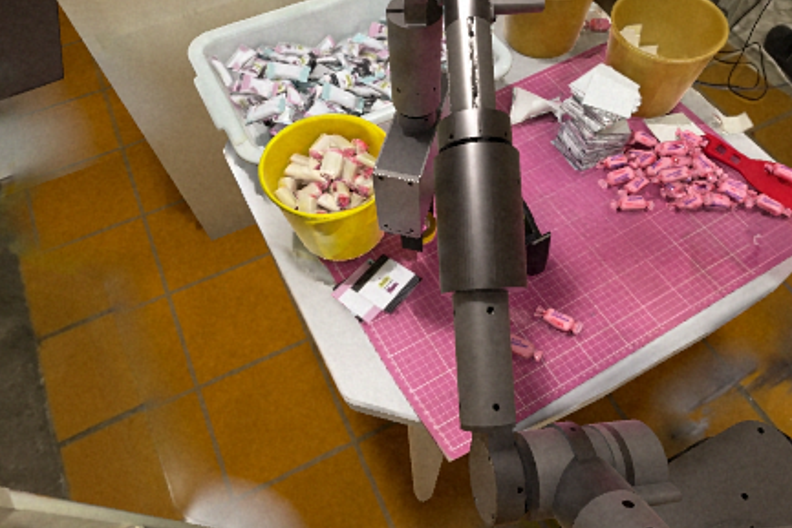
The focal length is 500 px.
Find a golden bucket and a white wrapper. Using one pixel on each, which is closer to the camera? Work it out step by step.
Golden bucket: pixel (679, 53), depth ≈ 77.4 cm
White wrapper: pixel (602, 97), depth ≈ 67.5 cm
Depths: 67.5 < 77.4
Answer: white wrapper
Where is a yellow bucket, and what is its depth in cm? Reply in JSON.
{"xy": [359, 238], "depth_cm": 61.4}
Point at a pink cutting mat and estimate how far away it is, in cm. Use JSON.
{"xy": [690, 256], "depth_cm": 65.8}
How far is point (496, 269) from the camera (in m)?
0.314
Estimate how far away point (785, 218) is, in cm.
68.5
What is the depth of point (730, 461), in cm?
95.7
